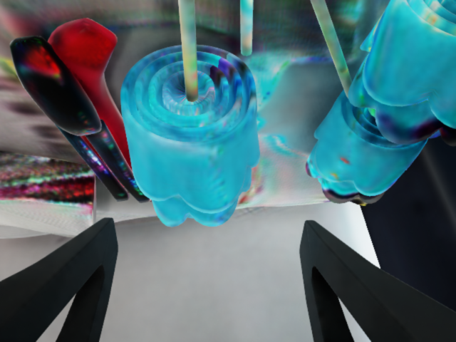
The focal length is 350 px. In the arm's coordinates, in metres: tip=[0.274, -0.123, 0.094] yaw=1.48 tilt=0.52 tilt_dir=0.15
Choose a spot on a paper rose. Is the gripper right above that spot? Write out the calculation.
Paper rose: pixel (201, 179)
Going straight down, the gripper lands at: (205, 190)
Error right in the picture ≈ -0.001 m
Error up in the picture ≈ 0.006 m
Picture right, in the arm's axes = (cos(yaw), sin(yaw)) = (cos(1.48), sin(1.48)) = (0.091, 0.996)
Picture up, in the arm's axes = (-sin(yaw), cos(yaw)) = (-0.996, 0.091)
Move = error right * picture right + error up * picture up = -0.001 * (0.091, 0.996) + 0.006 * (-0.996, 0.091) = (-0.006, 0.000) m
Target = tip + move = (0.274, -0.123) + (-0.006, 0.000) = (0.268, -0.123) m
Length of the move = sqrt((-0.006)^2 + 0.000^2) = 0.006 m
Lined up (within 0.02 m)? 0.006 < 0.02, so yes
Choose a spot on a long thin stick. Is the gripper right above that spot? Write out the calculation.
Long thin stick: pixel (246, 39)
Going straight down, the gripper lands at: (205, 190)
Error right in the picture ≈ 0.020 m
Error up in the picture ≈ 0.027 m
Picture right, in the arm's axes = (cos(yaw), sin(yaw)) = (cos(1.48), sin(1.48)) = (0.091, 0.996)
Picture up, in the arm's axes = (-sin(yaw), cos(yaw)) = (-0.996, 0.091)
Move = error right * picture right + error up * picture up = 0.020 * (0.091, 0.996) + 0.027 * (-0.996, 0.091) = (-0.025, 0.022) m
Target = tip + move = (0.274, -0.123) + (-0.025, 0.022) = (0.249, -0.101) m
Length of the move = sqrt((-0.025)^2 + 0.022^2) = 0.033 m
Lined up (within 0.02 m)? 0.033 >= 0.02, so no
